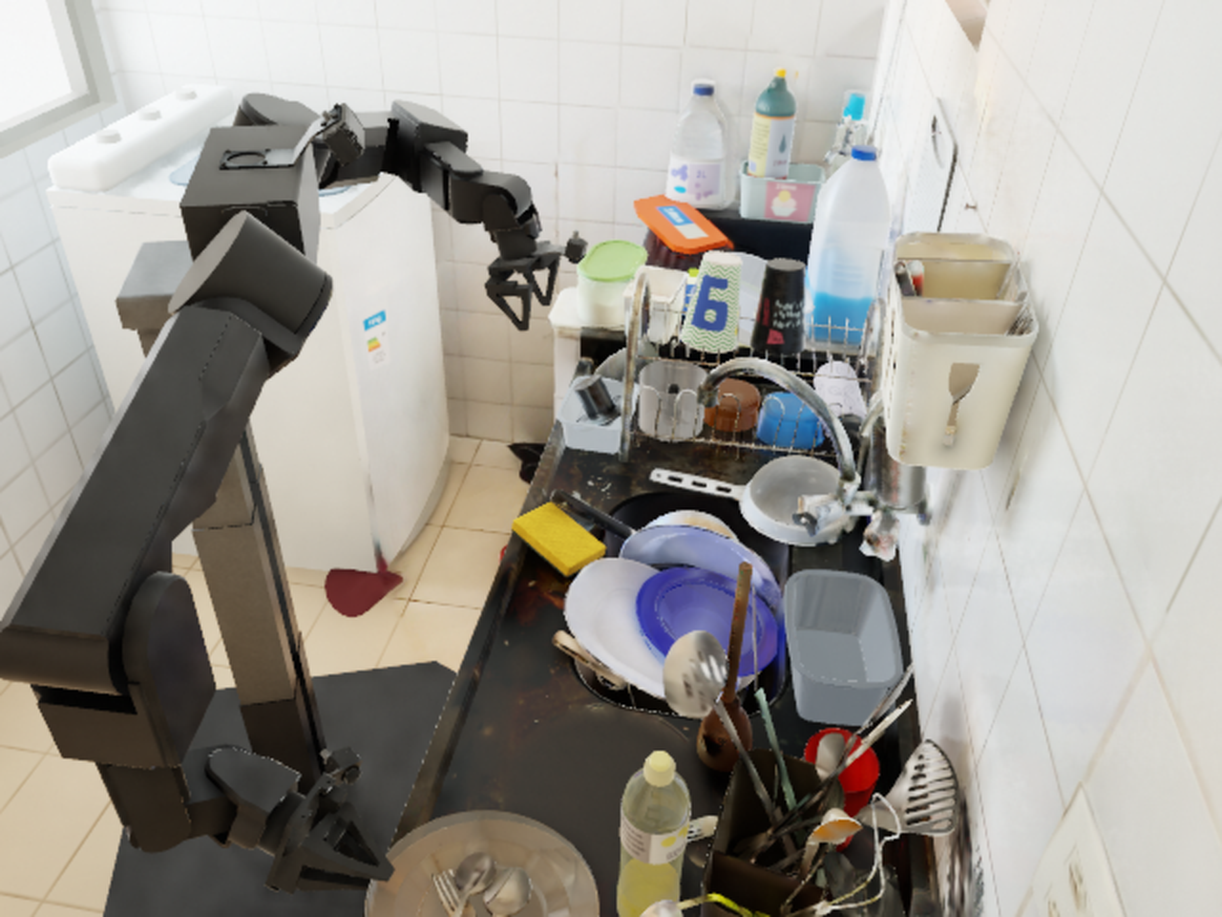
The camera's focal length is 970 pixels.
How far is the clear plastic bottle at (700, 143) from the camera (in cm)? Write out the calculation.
Actual size ≈ 12.7 cm
Edge pixels: (672, 142), (725, 144)
Size in pixels = √((725 - 672)² + (144 - 142)²) = 53 px
Depth = focal length × actual size / size in pixels = 970 × 12.7 / 53 = 232.4 cm
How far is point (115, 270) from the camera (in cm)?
211.2
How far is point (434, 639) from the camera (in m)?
2.362
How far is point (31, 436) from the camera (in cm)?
239.8
